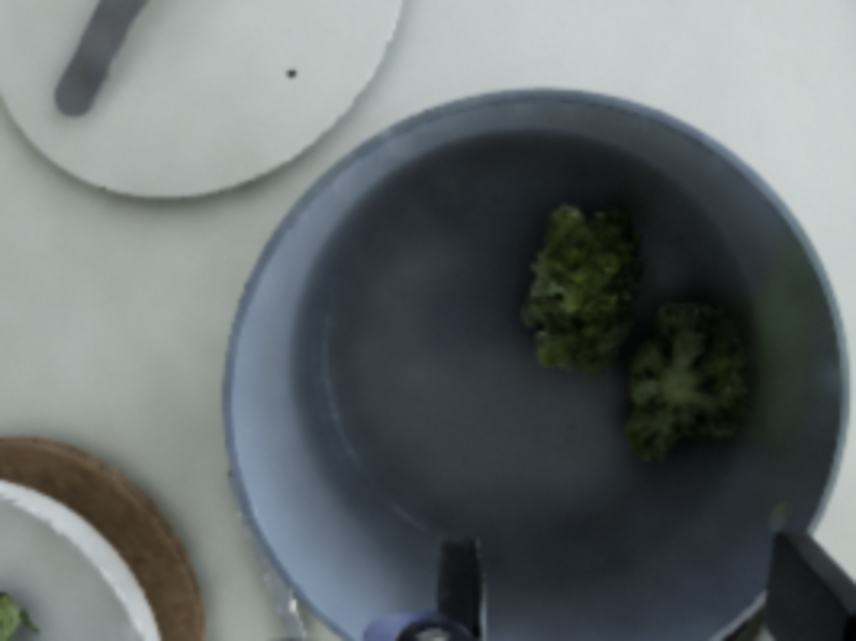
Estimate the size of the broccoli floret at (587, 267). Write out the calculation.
Real size ≈ 6.6 cm
Edge pixels: (566, 367), (601, 206)
Size in the image = √((601 - 566)² + (367 - 206)²) = 165 px
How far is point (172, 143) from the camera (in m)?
0.333
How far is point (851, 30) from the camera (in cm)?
32.5
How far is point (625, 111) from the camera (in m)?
0.225
